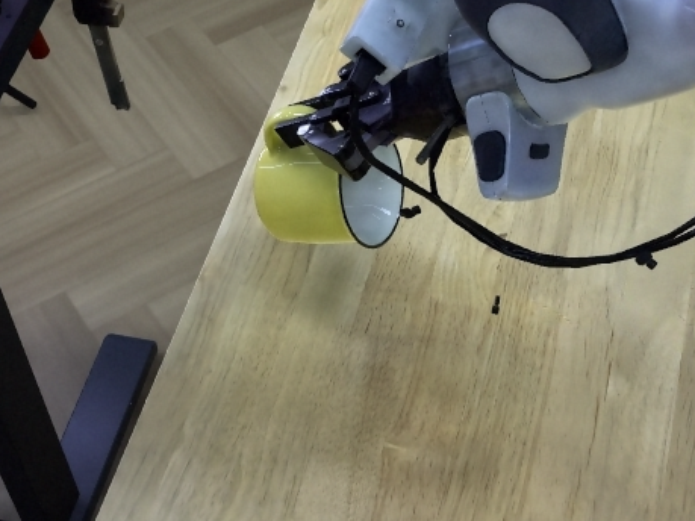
Estimate the distance between the camera and the point at 426,100. Answer in m. Use a full sentence.
Looking through the camera, the point at 426,100 is about 0.877 m away.

the depth at the point at 623,365? Answer in m. Use a full sentence.
The point at 623,365 lies at roughly 1.030 m from the camera.

Estimate the camera's range to the point at 280,44. Answer in m. Use a full sentence.
The depth of the point at 280,44 is 2.353 m.

Tell me the distance from the camera to the point at 636,332. Answer in m. Use a full sentence.
The z-distance from the camera to the point at 636,332 is 1.050 m.

What's the depth of the point at 626,70 in this frame? Answer in m. Use a full sentence.
Along the camera's viewing axis, the point at 626,70 is 0.781 m out.

Find the distance between the point at 426,100 and the point at 623,365. Answer in m. Use a full sentence.
The straight-line distance between the point at 426,100 and the point at 623,365 is 0.288 m.

What is the depth value of the point at 205,93? Answer in m. Use a full sentence.
The point at 205,93 sits 2.283 m from the camera.

What's the distance from my viewpoint to the point at 162,227? Answer in m. Use a full sentence.
The distance between the camera and the point at 162,227 comes out to 2.088 m.

